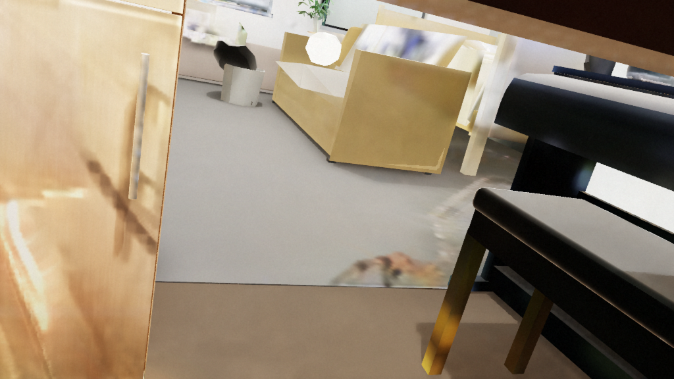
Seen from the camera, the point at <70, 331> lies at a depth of 745 mm.
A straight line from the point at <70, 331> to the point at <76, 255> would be 135 mm long.
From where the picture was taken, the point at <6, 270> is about 683 mm away.
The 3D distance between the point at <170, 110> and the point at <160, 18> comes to 124 mm.
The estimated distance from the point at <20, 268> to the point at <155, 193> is 218 mm.
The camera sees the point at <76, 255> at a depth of 706 mm.
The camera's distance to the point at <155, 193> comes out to 708 mm.
